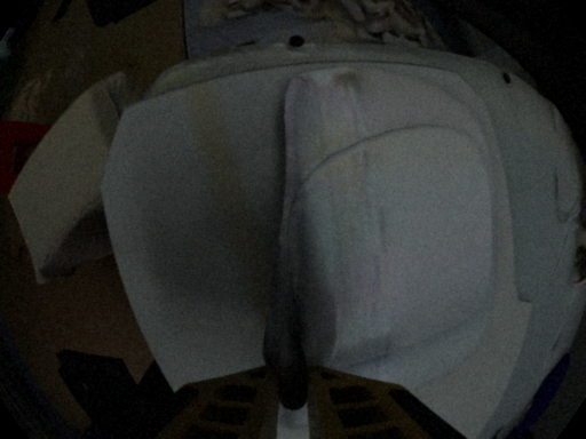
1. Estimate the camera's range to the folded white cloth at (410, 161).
Roughly 10.0 centimetres
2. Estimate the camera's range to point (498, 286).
Roughly 12.8 centimetres
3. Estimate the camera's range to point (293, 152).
Roughly 8.8 centimetres
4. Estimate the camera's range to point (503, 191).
Roughly 11.9 centimetres
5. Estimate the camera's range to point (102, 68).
Roughly 65.9 centimetres
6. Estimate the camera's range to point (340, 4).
Roughly 63.9 centimetres
